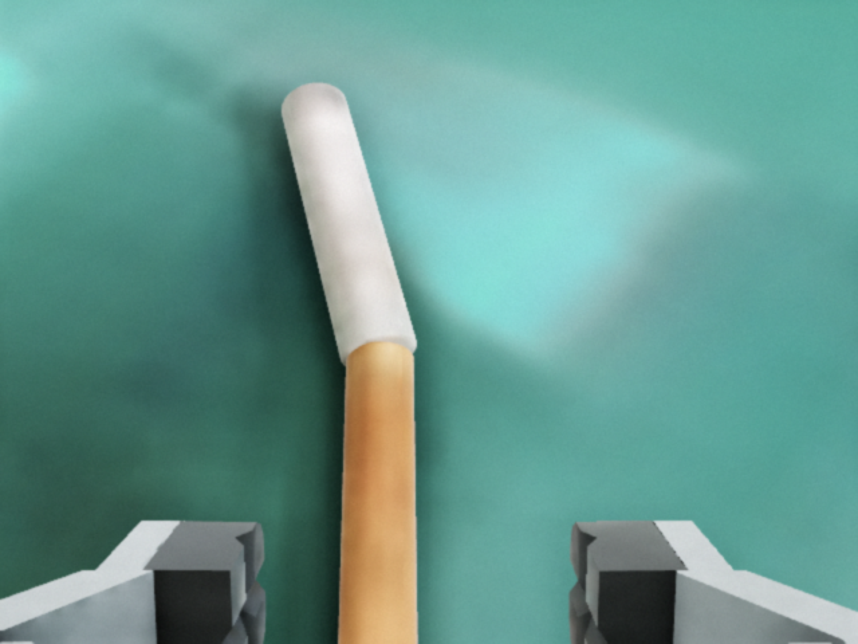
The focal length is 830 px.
Relative to the gripper, point (321, 259) is on the left.
Only counting the approach direction, the bent stick @ (376, 427) is forward of the fingertip plane by 0.03 metres.
The Euclidean distance from the gripper fingertips to point (7, 236) is 0.11 metres.
The off-center distance of point (841, 281) from the gripper centerline is 0.08 metres to the right.
In the plane at right angles to the fingers, the tool must move to align with the bent stick @ (376, 427) by 0.01 metres to the left and 0.01 metres up.
In the end effector frame, the vertical misalignment between the approach axis and point (321, 259) is 0.04 metres up.
The depth of point (841, 281) is 0.17 metres.
The forward distance from the fingertips along the approach axis to point (321, 259) is 0.05 metres.
